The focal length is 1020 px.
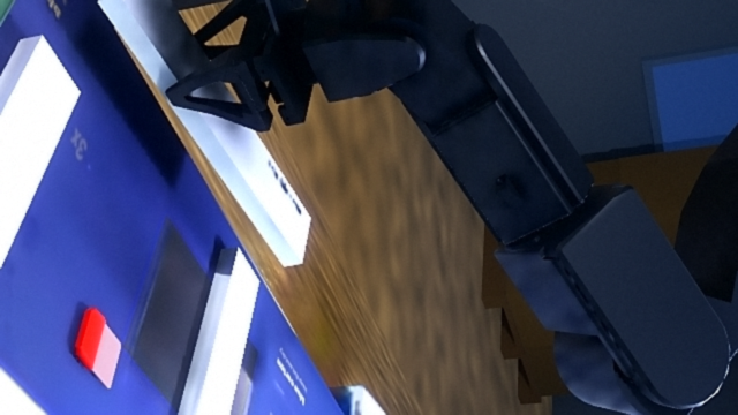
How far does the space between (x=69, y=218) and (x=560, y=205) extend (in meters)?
0.361

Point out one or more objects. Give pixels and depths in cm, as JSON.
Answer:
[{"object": "red pink block", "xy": [99, 357], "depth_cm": 75.9}, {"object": "long white box", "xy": [253, 171], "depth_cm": 84.2}]

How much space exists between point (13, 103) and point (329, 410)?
65.0 cm

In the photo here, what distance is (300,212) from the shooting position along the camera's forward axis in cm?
91.4

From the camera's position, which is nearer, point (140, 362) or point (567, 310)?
point (567, 310)

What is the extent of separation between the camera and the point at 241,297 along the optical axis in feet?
3.195

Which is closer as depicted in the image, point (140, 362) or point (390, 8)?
point (390, 8)

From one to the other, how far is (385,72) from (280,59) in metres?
0.075

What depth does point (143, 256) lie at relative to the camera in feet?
2.781

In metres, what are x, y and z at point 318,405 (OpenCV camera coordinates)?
(-0.058, 0.230, 1.183)

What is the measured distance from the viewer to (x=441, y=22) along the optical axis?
712mm

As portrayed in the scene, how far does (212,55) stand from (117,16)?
0.104 meters

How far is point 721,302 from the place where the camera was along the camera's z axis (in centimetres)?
77.5

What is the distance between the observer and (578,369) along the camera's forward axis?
0.789m

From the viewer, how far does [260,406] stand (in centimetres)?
102.9

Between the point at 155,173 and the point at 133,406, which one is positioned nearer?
the point at 133,406

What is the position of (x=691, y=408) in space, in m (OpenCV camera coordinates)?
(0.241, 0.151, 0.761)

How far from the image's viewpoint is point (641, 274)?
2.392 feet
